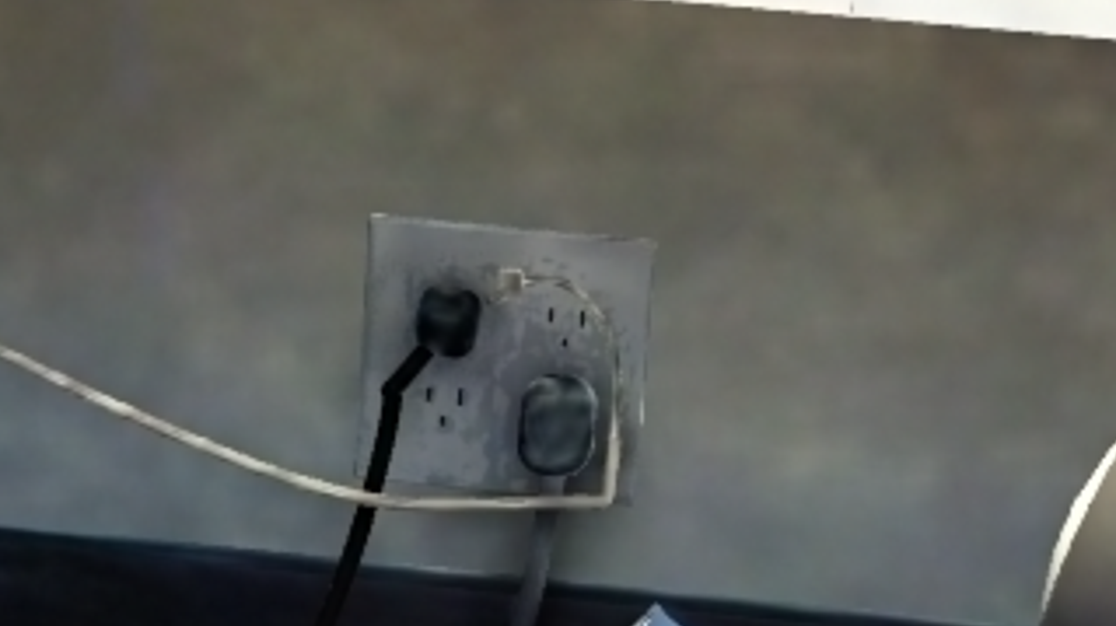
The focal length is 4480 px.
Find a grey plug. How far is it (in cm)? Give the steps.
Position in the image: (544, 410)
Endpoints: (558, 374), (558, 475)
Apparent size = 475 - 374 = 101 px
True size ≈ 4.1 cm
Depth = focal length · true size / apparent size = 4480 · 4.1 / 101 = 181.9 cm
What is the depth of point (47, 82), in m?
1.80
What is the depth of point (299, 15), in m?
1.77
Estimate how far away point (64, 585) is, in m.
1.86
